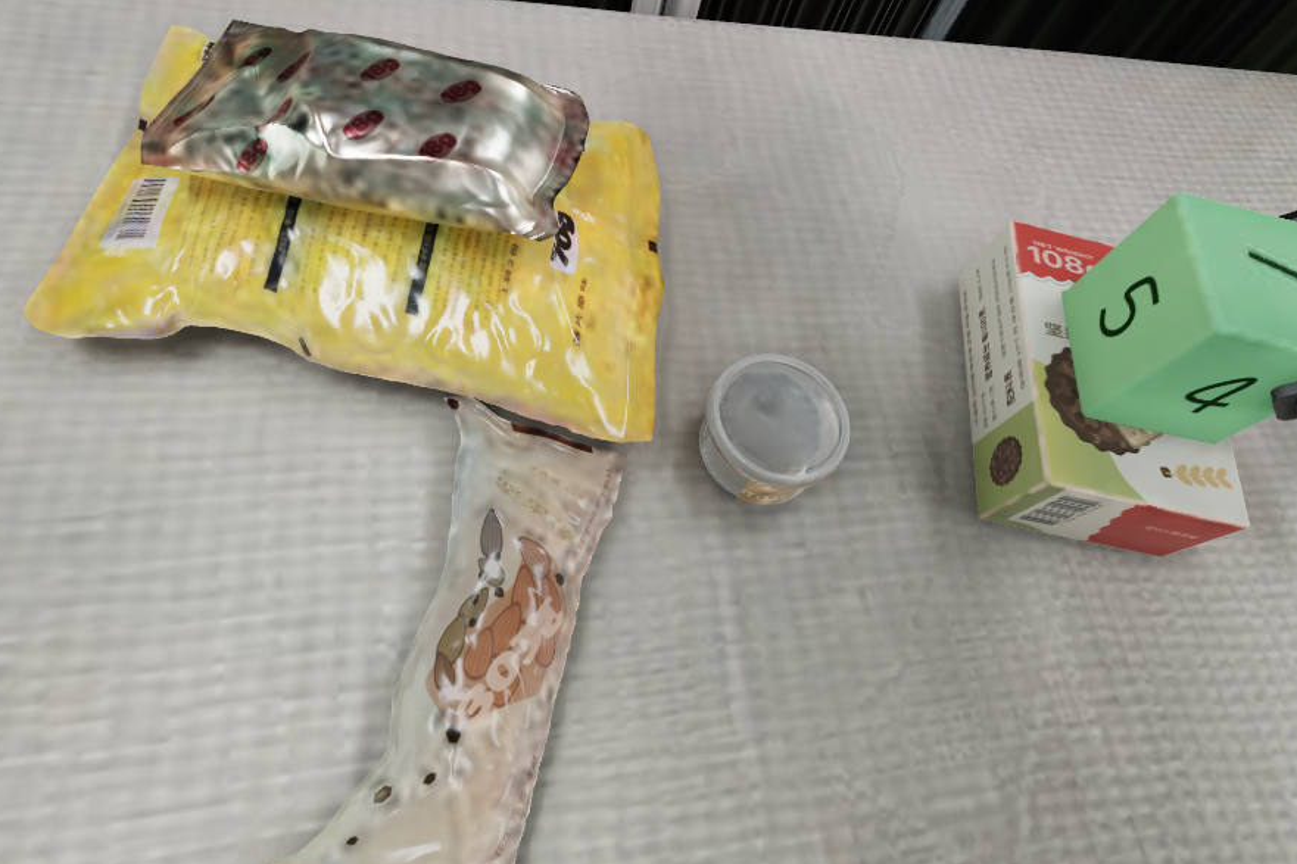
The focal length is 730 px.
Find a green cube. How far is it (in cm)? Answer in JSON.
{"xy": [1194, 302], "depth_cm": 27.3}
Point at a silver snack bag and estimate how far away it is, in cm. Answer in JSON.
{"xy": [504, 134], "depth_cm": 28.1}
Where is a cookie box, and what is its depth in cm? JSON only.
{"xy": [1138, 492], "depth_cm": 31.0}
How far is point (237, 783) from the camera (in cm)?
24.3
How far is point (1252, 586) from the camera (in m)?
0.36
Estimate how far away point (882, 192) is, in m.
0.43
